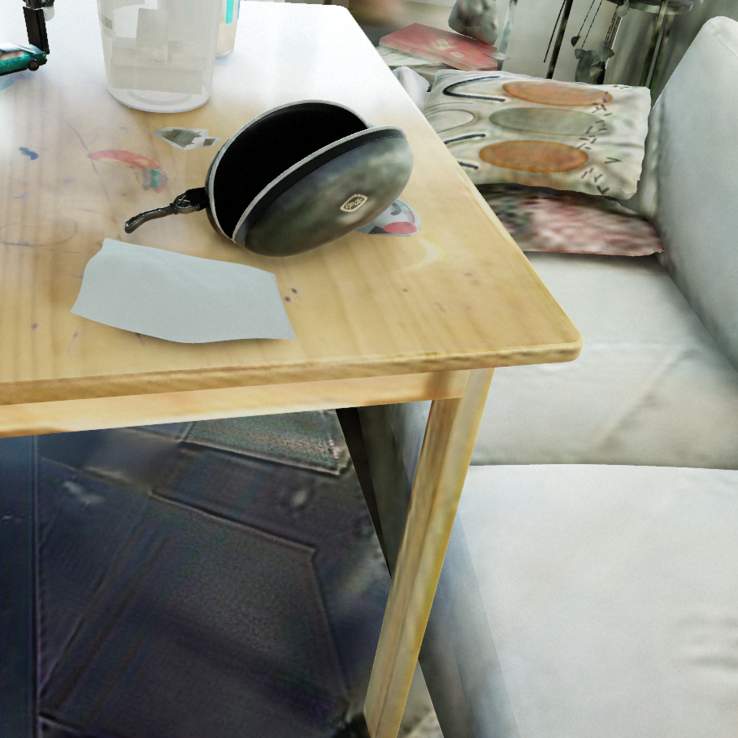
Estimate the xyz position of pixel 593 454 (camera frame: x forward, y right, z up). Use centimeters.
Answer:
(126.6, 31.4, -12.0)

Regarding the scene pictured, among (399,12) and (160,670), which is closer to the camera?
(160,670)

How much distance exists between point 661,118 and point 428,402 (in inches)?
34.83

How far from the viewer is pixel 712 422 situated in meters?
1.360

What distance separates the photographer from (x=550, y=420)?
51.22 inches

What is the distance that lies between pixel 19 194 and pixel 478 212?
0.331 metres

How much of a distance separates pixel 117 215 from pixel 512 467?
72.7 centimetres

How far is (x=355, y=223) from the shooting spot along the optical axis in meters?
0.607

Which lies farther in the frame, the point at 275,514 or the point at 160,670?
the point at 275,514

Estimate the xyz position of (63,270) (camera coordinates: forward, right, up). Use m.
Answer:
(0.553, -0.188, 0.061)

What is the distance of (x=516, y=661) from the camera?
97.4cm

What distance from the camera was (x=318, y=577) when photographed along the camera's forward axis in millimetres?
1067

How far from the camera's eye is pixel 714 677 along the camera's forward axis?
3.242ft

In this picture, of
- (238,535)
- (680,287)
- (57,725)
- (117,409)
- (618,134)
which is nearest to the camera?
(117,409)

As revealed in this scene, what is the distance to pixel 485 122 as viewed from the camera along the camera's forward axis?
175.1 cm

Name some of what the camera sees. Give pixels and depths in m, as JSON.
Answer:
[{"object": "patterned cushion", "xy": [476, 128], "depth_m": 1.745}, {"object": "green toy car", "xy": [16, 61], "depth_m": 0.741}, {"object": "red book", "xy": [444, 52], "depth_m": 2.011}, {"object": "black case", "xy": [249, 195], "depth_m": 0.640}, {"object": "grey sheet", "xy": [217, 307], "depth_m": 0.522}]

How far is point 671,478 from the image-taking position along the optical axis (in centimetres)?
122.8

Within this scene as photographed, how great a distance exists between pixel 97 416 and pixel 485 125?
4.446 feet
